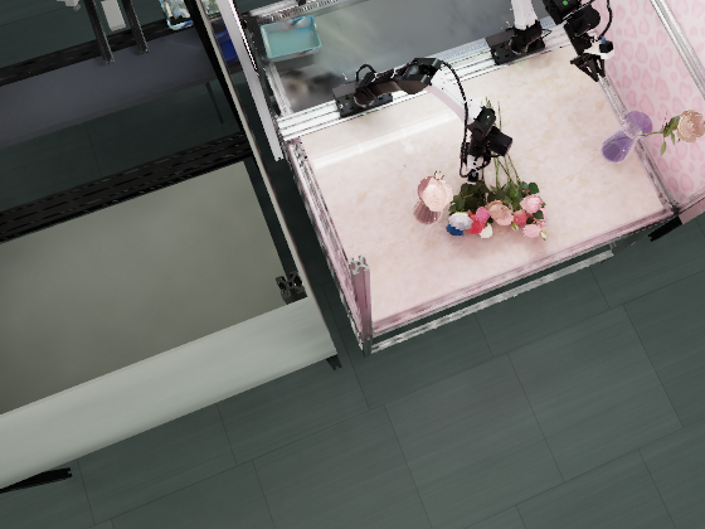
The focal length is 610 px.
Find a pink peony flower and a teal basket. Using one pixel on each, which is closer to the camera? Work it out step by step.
Pink peony flower: pixel (535, 207), depth ≈ 199.6 cm
Teal basket: pixel (276, 38), depth ≈ 222.1 cm
Comparison: 199.6 < 222.1
Closer: pink peony flower
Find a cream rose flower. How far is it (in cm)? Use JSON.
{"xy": [696, 124], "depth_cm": 172.1}
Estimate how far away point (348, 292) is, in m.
2.047
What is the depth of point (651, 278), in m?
2.884
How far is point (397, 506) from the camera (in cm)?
256.9
